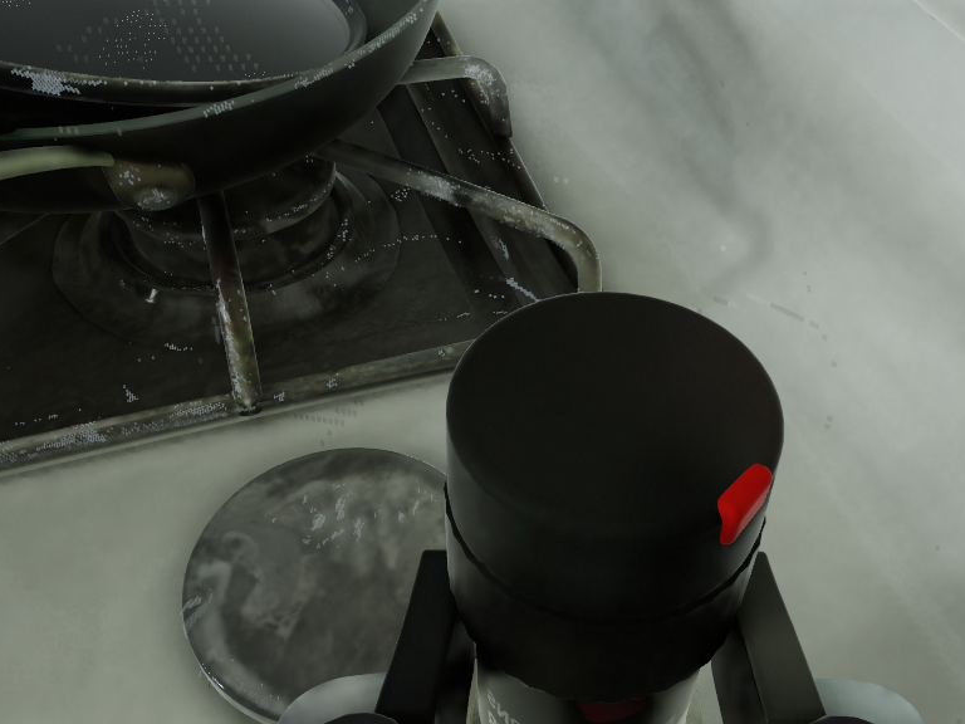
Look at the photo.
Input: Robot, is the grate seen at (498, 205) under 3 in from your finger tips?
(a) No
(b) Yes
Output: a
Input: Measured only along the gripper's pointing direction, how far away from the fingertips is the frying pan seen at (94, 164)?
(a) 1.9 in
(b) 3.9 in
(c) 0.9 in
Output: b
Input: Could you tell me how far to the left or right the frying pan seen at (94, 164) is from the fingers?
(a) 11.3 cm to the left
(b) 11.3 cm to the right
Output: a
